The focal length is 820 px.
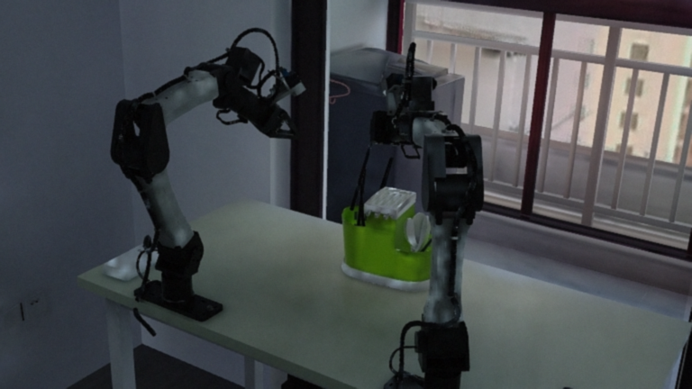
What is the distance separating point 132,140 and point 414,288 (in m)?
0.693

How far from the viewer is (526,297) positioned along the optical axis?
5.952 feet

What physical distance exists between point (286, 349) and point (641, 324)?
0.744 meters

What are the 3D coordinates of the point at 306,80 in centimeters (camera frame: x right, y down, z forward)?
(-11.1, -32.3, 233.5)

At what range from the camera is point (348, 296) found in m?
1.792

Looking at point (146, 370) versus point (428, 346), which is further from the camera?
point (146, 370)

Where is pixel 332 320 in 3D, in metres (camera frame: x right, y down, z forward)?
(-0.027, 0.259, 1.696)

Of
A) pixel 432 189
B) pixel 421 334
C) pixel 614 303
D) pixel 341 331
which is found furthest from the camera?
pixel 614 303

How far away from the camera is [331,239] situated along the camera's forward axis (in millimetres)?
2069

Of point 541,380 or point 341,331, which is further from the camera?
point 341,331

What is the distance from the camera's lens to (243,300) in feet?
5.783

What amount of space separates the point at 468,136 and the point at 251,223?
37.03 inches

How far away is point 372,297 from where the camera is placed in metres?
1.792

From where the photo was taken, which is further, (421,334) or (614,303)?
(614,303)

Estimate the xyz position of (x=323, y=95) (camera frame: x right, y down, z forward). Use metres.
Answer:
(-0.065, -0.281, 2.340)

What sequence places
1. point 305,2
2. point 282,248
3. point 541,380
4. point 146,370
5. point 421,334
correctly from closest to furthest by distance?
point 421,334 → point 541,380 → point 282,248 → point 305,2 → point 146,370

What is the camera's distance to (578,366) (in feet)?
5.128

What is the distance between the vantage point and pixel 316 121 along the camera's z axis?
235.7 cm

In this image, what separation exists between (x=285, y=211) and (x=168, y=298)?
589 mm

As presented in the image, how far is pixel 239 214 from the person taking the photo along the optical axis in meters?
2.203

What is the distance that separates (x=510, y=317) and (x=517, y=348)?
12.1cm

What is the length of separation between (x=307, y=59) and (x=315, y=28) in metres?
0.095

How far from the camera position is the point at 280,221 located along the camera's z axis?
2166mm
